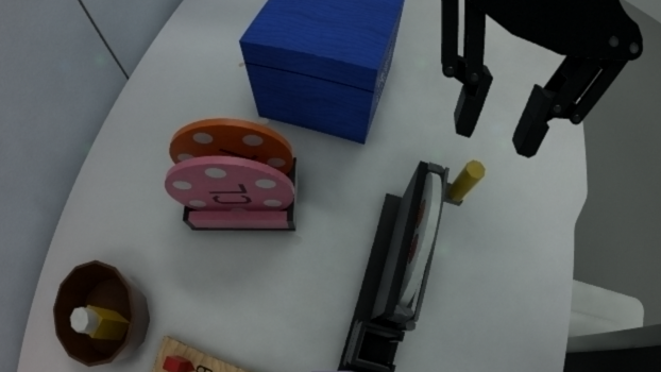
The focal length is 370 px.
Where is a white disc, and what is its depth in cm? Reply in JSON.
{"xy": [411, 270], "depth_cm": 22.1}
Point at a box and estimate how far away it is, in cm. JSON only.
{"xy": [297, 79], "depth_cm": 29.3}
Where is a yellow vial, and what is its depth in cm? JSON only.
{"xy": [89, 324], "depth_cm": 23.8}
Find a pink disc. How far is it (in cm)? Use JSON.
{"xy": [239, 192], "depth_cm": 27.8}
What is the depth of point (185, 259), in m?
0.32
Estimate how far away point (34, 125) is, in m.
0.27
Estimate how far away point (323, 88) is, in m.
0.29
